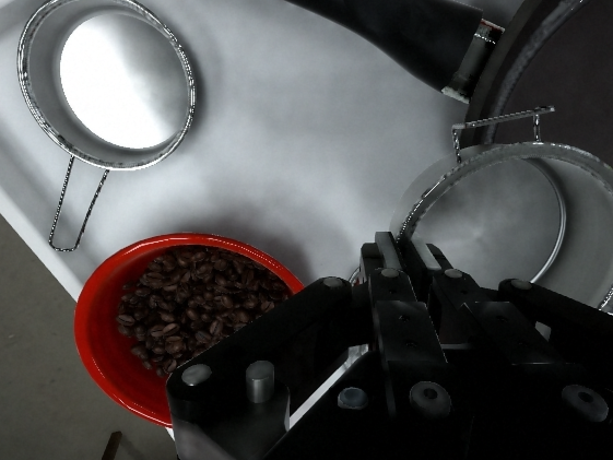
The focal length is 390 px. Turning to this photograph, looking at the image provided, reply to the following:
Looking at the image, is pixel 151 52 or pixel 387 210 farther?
pixel 387 210

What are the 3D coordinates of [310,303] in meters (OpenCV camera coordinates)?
(0.001, 0.020, 0.108)

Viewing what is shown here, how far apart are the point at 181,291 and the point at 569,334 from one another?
24.1 cm

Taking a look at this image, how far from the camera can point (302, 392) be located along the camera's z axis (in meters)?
0.105

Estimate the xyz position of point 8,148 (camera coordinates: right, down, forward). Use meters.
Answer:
(-0.197, -0.054, 0.265)

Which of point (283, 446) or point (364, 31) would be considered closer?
point (283, 446)

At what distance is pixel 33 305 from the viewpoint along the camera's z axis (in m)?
1.196

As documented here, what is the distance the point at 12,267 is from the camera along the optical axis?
114.5 centimetres

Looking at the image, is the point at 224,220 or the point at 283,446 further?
the point at 224,220

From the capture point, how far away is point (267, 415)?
0.261 ft

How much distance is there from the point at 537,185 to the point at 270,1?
180 mm

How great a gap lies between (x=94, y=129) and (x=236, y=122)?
3.65 inches

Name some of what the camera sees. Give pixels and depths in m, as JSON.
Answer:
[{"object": "small silver saucepan", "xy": [98, 47], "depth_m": 0.240}]

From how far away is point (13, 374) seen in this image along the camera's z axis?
130.0cm

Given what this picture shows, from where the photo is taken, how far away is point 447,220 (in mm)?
182

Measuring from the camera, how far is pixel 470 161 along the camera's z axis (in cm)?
13.6

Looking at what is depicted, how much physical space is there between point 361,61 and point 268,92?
2.43 inches

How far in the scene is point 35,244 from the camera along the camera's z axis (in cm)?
26.5
